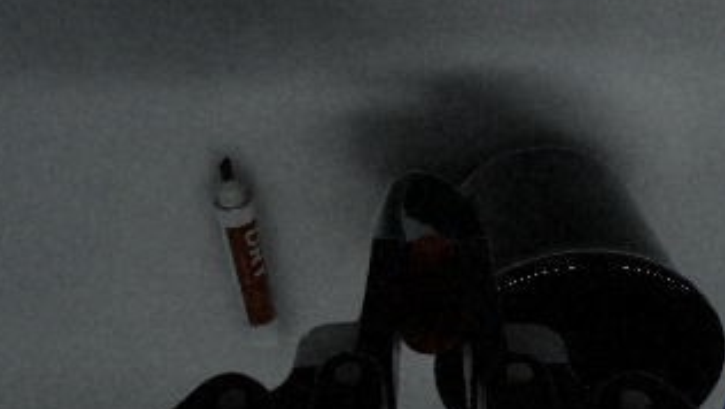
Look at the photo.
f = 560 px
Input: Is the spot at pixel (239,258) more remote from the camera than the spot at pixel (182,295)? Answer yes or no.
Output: no
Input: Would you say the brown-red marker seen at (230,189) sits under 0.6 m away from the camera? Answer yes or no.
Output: yes
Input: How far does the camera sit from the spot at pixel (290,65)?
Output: 0.242 m
